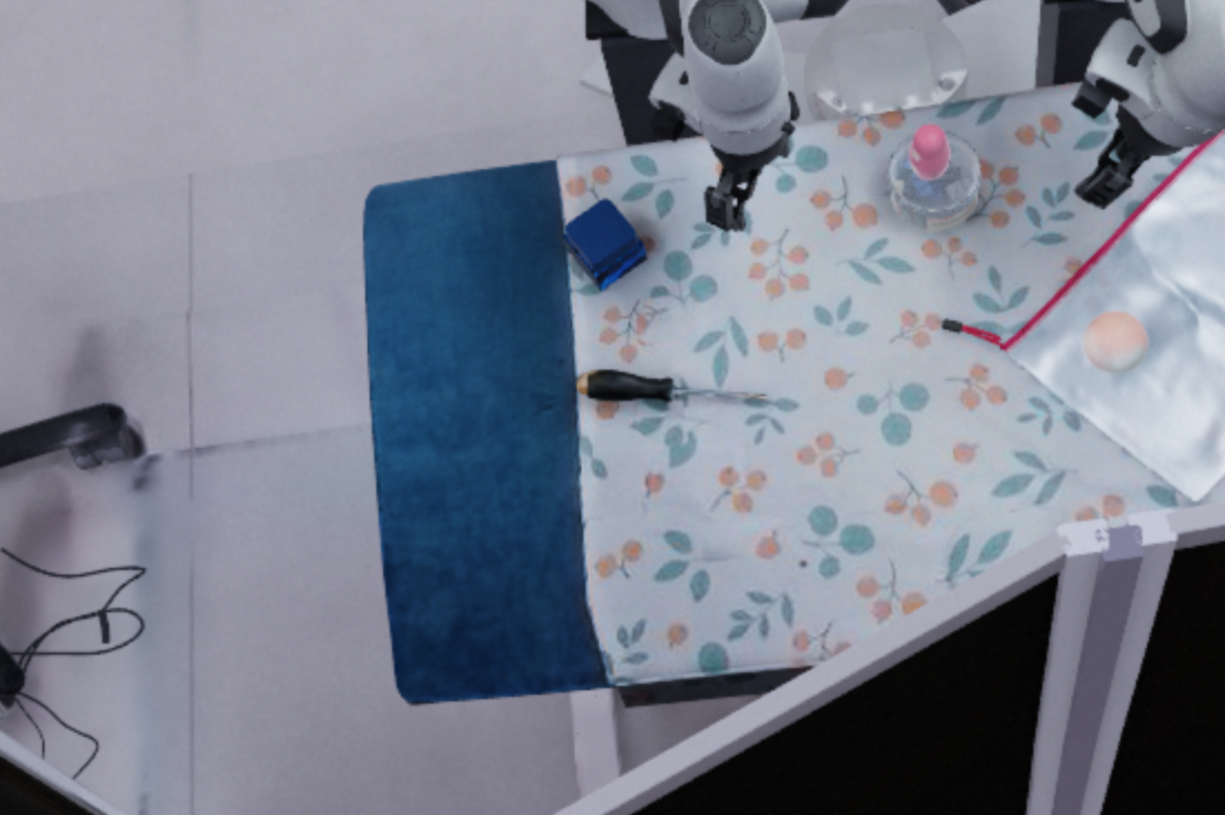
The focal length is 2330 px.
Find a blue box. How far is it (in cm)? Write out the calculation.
Pixel: (611, 257)
Endpoints: (583, 213), (625, 274)
Apparent size = sqrt((625 - 583)^2 + (274 - 213)^2) = 74 px
True size: about 8.1 cm
Distance from the camera = focal length * true size / apparent size = 2330 * 8.1 / 74 = 255.0 cm
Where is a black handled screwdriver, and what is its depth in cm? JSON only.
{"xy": [620, 390], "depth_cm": 240.9}
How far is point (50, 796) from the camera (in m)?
2.29
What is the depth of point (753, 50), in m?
2.06
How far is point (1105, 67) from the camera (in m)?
2.07
